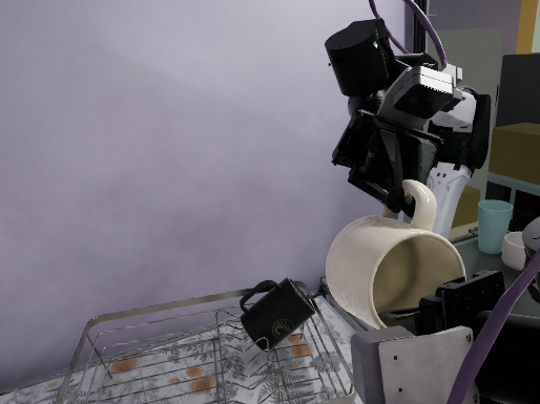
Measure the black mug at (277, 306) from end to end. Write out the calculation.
Actual size ≈ 12.3 cm
Endpoints: (246, 332), (299, 288)
Size in the image = √((299 − 246)² + (332 − 288)²) = 69 px
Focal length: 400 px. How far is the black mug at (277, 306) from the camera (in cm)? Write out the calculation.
Depth = focal length × actual size / size in the image = 400 × 12.3 / 69 = 71.3 cm
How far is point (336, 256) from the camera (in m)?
0.367
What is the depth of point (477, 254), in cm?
108.5
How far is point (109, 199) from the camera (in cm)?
76.9
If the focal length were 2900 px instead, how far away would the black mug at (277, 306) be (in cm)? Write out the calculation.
Depth = focal length × actual size / size in the image = 2900 × 12.3 / 69 = 517.0 cm
